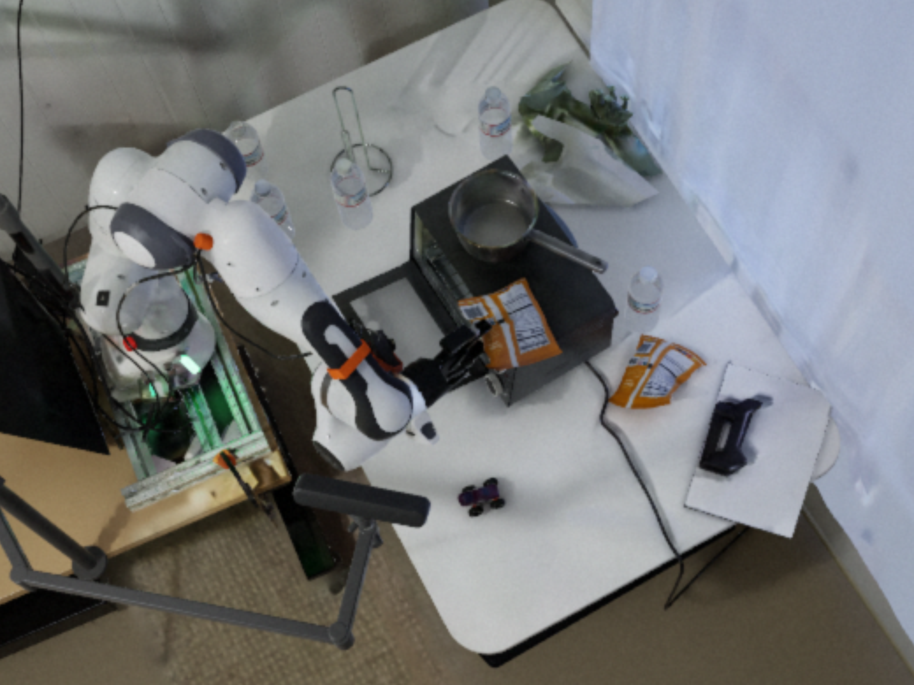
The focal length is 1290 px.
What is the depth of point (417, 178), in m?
2.562
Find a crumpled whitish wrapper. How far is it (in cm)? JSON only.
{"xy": [587, 181], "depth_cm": 249.8}
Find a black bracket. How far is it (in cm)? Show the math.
Position in the image: (728, 415)
Opposite edges: (720, 474), (739, 402)
Apparent span = √((739 - 720)² + (474 - 402)²) = 74 px
Physical span ≈ 13.7 cm
Depth = focal length · physical span / apparent span = 1290 · 13.7 / 74 = 238.8 cm
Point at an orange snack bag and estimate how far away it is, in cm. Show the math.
Position in the image: (524, 324)
Opposite edges: (494, 293), (526, 365)
Apparent span = √((526 - 494)² + (365 - 293)²) = 79 px
Physical span ≈ 13.9 cm
Depth = focal length · physical span / apparent span = 1290 · 13.9 / 79 = 227.0 cm
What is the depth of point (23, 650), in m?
3.001
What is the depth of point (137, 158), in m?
1.809
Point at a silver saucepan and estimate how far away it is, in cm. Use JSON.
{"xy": [501, 225], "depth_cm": 227.8}
